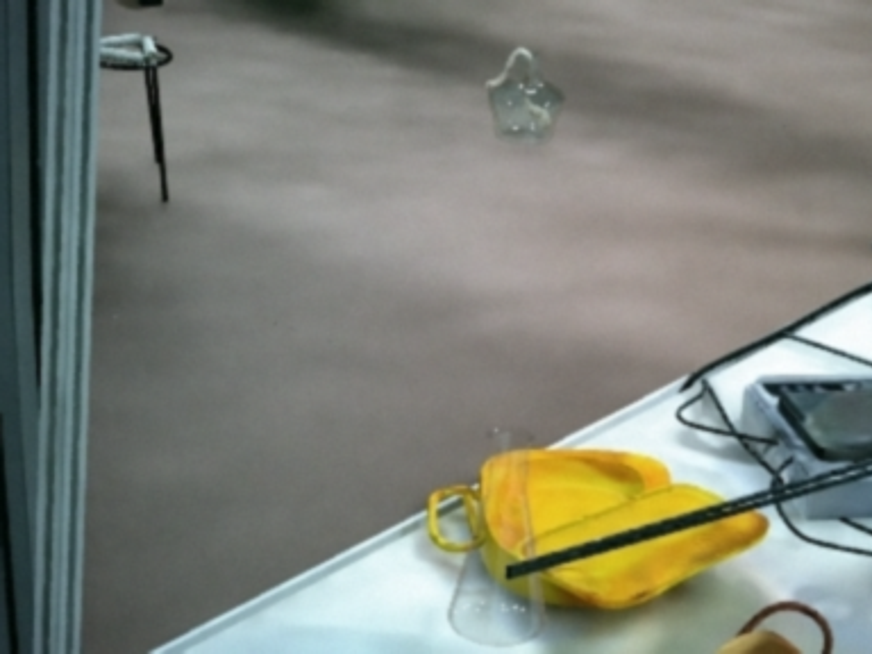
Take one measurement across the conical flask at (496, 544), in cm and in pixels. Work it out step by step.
Physical size: about 15.0 cm
Edges: (496, 426), (496, 647)
Apparent size = 647 - 426 = 221 px
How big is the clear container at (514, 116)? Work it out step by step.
Physical size: about 9.8 cm
Edges: (515, 50), (535, 145)
Apparent size = sqrt((535 - 515)^2 + (145 - 50)^2) = 97 px
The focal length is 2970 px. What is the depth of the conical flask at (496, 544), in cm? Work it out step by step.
Distance = focal length * physical size / apparent size = 2970 * 15.0 / 221 = 201.6 cm
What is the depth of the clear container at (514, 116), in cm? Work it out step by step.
Distance = focal length * physical size / apparent size = 2970 * 9.8 / 97 = 300.1 cm
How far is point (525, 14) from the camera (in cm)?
346.6
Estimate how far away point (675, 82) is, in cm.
326.2
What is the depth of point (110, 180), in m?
2.820
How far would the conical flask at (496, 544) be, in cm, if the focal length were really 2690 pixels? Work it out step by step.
Distance = focal length * physical size / apparent size = 2690 * 15.0 / 221 = 182.6 cm
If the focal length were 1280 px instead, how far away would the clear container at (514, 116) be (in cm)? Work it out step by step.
Distance = focal length * physical size / apparent size = 1280 * 9.8 / 97 = 129.3 cm
